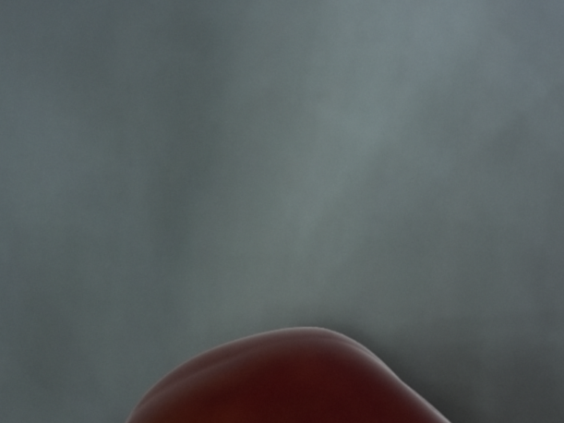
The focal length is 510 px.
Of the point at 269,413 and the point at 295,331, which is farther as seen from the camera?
the point at 295,331

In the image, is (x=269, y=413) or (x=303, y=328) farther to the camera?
(x=303, y=328)

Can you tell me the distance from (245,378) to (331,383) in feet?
0.044

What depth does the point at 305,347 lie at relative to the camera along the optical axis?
0.274ft

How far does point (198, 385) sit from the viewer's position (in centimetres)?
7.9

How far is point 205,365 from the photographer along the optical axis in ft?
0.289

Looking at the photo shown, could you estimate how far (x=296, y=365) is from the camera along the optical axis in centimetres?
7.8

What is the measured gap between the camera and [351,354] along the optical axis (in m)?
0.083

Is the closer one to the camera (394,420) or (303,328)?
(394,420)

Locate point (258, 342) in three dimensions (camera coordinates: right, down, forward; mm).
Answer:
(-4, 24, 90)

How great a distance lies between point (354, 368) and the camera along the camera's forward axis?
7.9cm

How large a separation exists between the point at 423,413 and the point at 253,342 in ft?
0.104

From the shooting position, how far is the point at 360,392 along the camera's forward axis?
0.241ft

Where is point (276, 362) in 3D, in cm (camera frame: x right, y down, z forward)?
(-0.1, 2.4, 8.0)

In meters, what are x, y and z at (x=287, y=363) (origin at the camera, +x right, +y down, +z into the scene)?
(0.001, 0.024, 0.079)

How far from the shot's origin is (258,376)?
0.077m

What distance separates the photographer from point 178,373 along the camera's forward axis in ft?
0.296
